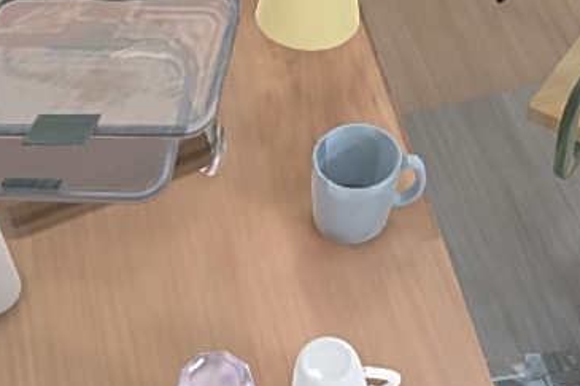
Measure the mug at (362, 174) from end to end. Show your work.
Physical span: about 11.6 cm
Edges: (315, 222), (396, 141)
Span in pixels = sqrt((396 - 315)^2 + (222 - 141)^2) = 115 px
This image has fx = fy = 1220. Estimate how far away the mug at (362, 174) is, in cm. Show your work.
Depth = focal length * physical span / span in pixels = 1220 * 11.6 / 115 = 123.1 cm
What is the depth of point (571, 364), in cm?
120.0
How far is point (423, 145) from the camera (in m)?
2.492
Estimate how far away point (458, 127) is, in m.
2.513
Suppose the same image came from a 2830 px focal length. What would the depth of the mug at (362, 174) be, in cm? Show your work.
Depth = focal length * physical span / span in pixels = 2830 * 11.6 / 115 = 285.5 cm
